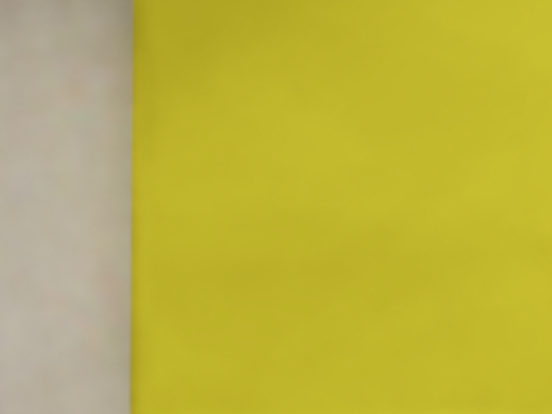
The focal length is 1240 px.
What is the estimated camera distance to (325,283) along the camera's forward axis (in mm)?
139

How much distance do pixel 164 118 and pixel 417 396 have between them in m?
0.042

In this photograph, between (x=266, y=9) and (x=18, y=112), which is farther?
(x=18, y=112)

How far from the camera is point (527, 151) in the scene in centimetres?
14.0

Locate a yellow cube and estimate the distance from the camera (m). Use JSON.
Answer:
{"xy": [343, 85], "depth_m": 0.140}

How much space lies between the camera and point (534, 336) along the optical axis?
0.139 meters

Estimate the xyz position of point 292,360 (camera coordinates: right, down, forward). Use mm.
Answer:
(2, 17, 138)

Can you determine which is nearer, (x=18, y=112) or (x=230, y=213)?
(x=230, y=213)

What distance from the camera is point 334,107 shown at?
14.0cm

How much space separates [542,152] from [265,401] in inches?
1.64

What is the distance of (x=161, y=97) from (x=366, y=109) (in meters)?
0.023

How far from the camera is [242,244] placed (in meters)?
0.139

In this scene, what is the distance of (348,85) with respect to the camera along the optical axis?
0.140 meters

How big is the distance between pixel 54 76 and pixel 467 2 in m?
0.084

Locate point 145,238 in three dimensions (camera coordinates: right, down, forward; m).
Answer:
(-0.015, 0.004, 0.139)

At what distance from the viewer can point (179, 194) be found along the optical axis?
0.456ft

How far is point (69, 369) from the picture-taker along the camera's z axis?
0.199 m
